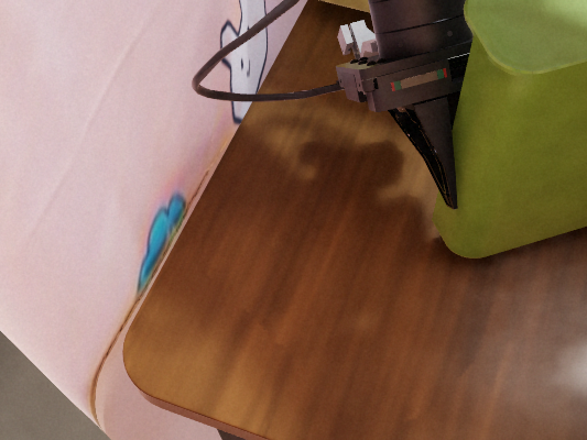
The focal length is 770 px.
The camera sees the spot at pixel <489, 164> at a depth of 42.7 cm.
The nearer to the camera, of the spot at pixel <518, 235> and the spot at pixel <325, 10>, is the spot at pixel <518, 235>.
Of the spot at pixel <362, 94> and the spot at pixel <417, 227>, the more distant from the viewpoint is the spot at pixel <417, 227>.
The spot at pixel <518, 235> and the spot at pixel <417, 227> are 7.8 cm apart.
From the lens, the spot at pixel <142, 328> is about 53.0 cm away.
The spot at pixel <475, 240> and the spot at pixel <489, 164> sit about 8.5 cm from each other.
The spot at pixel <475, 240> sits 49.9 cm from the camera.
